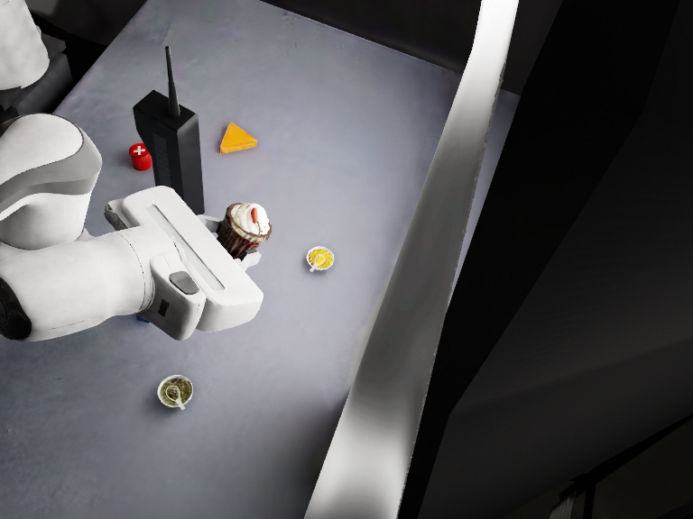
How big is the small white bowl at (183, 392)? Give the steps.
Physical span ≈ 4.2 cm
Edges: (167, 406), (183, 375)
Span in the image = √((183 - 167)² + (406 - 375)²) = 35 px
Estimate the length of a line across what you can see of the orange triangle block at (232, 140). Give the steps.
Physical span ≈ 4.4 cm
Edges: (223, 136), (249, 147)
Span in the image = √((249 - 223)² + (147 - 136)²) = 28 px
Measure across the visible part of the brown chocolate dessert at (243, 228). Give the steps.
Physical span ≈ 5.8 cm
Edges: (227, 208), (258, 246)
Span in the image = √((258 - 227)² + (246 - 208)²) = 49 px
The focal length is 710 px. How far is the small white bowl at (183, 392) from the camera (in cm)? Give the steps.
Depth = focal length · physical span / span in the image = 710 · 4.2 / 35 = 85.2 cm
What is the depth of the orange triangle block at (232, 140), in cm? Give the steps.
Depth = focal length · physical span / span in the image = 710 · 4.4 / 28 = 111.6 cm
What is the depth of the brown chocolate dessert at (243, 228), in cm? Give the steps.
Depth = focal length · physical span / span in the image = 710 · 5.8 / 49 = 84.0 cm
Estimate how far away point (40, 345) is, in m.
0.912
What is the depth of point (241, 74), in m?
1.227
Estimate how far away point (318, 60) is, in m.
1.271
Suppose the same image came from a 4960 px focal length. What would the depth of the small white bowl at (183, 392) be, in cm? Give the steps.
Depth = focal length · physical span / span in the image = 4960 · 4.2 / 35 = 595.2 cm
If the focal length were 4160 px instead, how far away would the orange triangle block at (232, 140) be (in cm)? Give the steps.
Depth = focal length · physical span / span in the image = 4160 · 4.4 / 28 = 653.7 cm
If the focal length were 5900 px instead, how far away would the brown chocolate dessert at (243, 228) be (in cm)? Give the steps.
Depth = focal length · physical span / span in the image = 5900 · 5.8 / 49 = 698.4 cm
